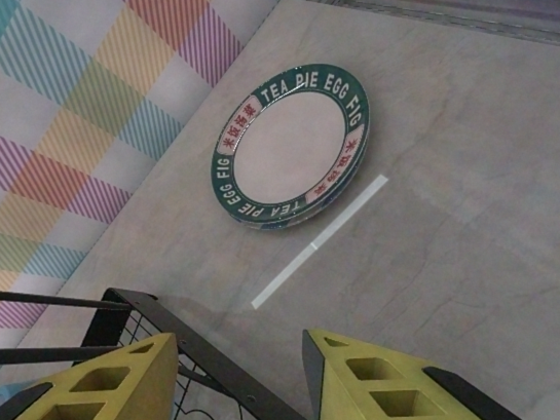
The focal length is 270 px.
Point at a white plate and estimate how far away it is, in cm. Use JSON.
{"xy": [295, 134], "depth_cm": 32.2}
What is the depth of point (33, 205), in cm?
48.7
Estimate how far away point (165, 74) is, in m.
0.455
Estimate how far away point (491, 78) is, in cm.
23.1
